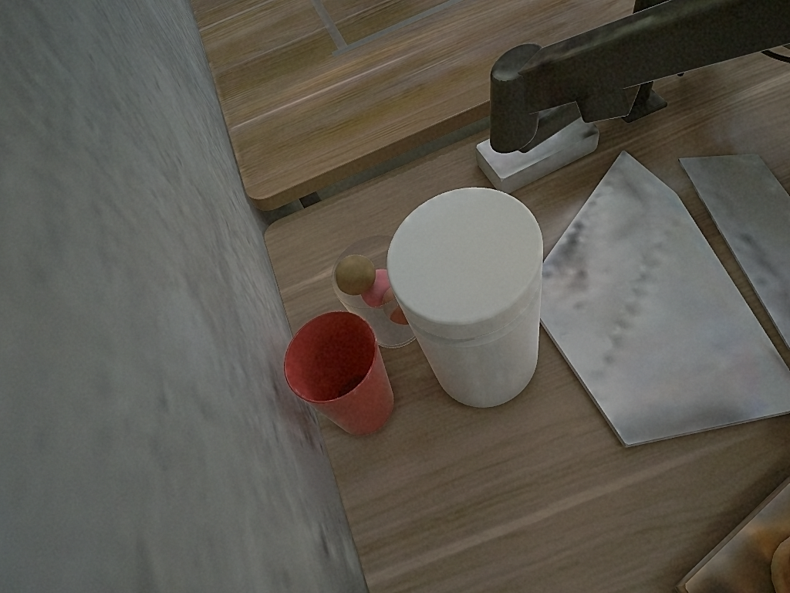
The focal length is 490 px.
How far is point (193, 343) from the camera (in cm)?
31.1
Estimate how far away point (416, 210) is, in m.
0.373
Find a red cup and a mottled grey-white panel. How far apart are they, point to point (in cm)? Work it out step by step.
Red cup: pixel (348, 367), depth ≈ 51.0 cm
Mottled grey-white panel: pixel (612, 286), depth ≈ 51.8 cm
Offset across the image ≈ 28.8 cm
Depth offset = 51.8 - 51.0 = 0.8 cm
Total distance = sqrt(offset across the image^2 + depth offset^2) = sqrt(28.8^2 + 0.8^2) = 28.8 cm
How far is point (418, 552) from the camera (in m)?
0.435
